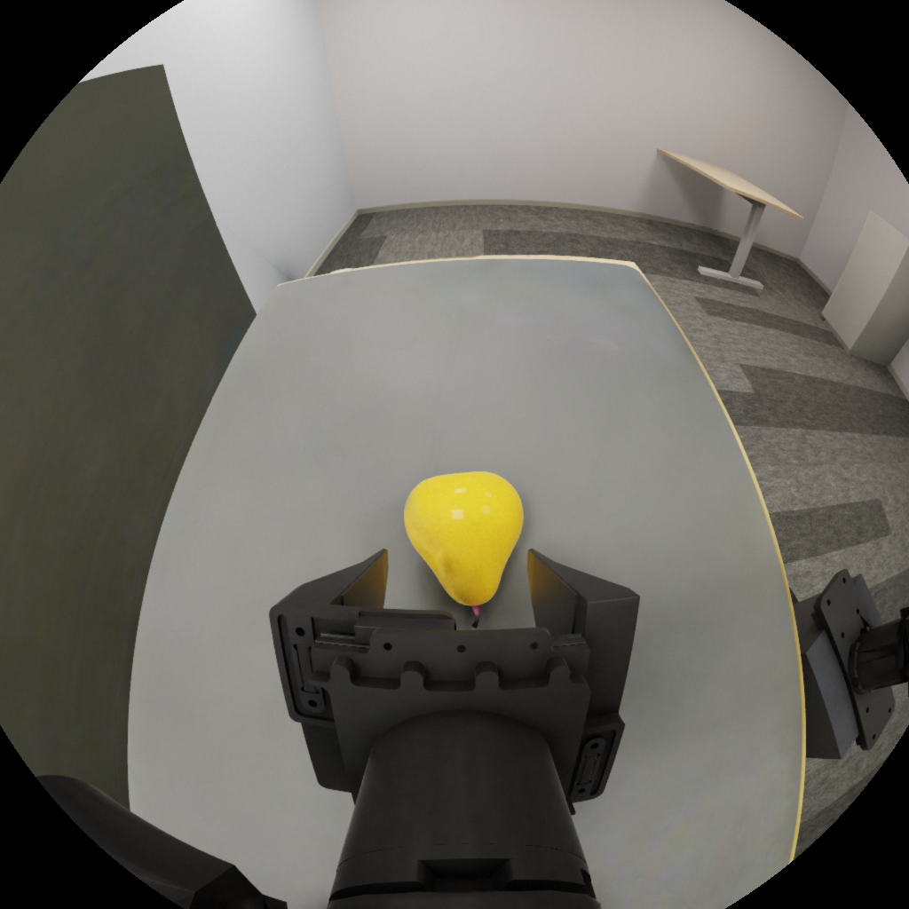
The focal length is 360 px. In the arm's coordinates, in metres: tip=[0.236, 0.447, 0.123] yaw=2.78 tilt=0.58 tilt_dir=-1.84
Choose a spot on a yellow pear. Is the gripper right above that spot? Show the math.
Yellow pear: pixel (473, 550)
Spot straight below the gripper: (460, 577)
Gap right in the image ≈ 0.008 m
Gap up in the image ≈ 0.010 m
Image right, in the arm's axes = (cos(yaw), sin(yaw)) = (cos(2.78), sin(2.78)) = (-0.935, 0.354)
Image up, in the arm's axes = (-sin(yaw), cos(yaw)) = (-0.354, -0.935)
Move = gap right × image right + gap up × image up = 0.008 × (-0.935, 0.354) + 0.010 × (-0.354, -0.935) = (-0.011, -0.007) m
Goal = tip + move = (0.236, 0.447) + (-0.011, -0.007) = (0.225, 0.440) m
Distance to move = √((-0.011)² + (-0.007)²) = 0.013 m
Lined up (within 0.02 m)? 0.013 < 0.02, so yes
